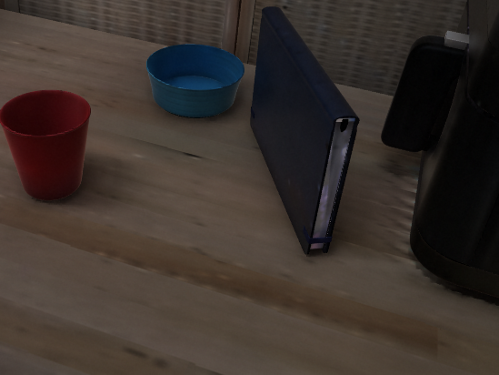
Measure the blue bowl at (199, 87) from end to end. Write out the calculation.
True span ~ 10.5 cm
Opposite edges: (149, 81), (240, 81)
Span in pixels = 240 - 149 = 91 px
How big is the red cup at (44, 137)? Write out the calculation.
True span ~ 10.2 cm
Opposite edges: (44, 90), (44, 200)
Span in pixels = 200 - 90 = 110 px
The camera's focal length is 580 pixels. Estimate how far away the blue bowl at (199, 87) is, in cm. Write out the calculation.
Depth = focal length * true span / span in pixels = 580 * 10.5 / 91 = 66.9 cm
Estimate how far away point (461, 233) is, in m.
0.458
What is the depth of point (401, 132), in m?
0.580
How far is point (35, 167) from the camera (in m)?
0.508
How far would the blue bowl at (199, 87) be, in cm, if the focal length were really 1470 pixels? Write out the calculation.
Depth = focal length * true span / span in pixels = 1470 * 10.5 / 91 = 169.6 cm
